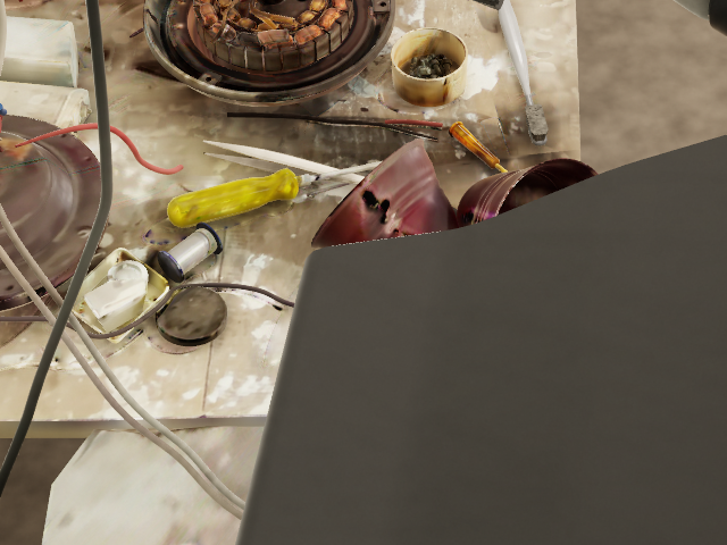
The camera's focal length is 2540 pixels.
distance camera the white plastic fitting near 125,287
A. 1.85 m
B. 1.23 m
A.

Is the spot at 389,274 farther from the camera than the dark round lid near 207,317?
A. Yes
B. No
B.

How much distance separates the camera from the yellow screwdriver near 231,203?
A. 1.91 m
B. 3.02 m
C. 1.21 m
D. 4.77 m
A.

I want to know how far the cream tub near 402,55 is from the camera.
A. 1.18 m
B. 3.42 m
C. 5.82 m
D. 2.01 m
D.

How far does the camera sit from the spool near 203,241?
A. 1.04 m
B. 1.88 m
B.

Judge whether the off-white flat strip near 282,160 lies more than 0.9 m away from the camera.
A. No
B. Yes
B.

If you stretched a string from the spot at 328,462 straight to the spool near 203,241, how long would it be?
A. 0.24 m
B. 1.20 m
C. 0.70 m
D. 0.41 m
C.

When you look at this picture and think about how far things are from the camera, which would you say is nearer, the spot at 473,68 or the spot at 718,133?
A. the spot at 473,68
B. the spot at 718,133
A.

